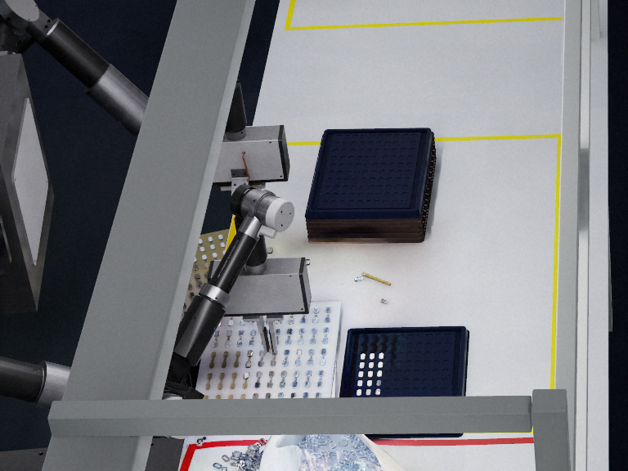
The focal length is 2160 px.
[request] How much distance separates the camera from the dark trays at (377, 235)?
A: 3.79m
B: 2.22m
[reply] A
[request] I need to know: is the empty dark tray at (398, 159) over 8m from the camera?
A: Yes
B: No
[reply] B
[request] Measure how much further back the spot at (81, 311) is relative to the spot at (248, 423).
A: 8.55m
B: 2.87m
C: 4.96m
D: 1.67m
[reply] B
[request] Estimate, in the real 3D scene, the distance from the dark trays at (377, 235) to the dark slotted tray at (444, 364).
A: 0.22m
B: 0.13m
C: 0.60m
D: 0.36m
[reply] D
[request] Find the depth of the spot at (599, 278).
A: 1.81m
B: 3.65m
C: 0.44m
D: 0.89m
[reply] B
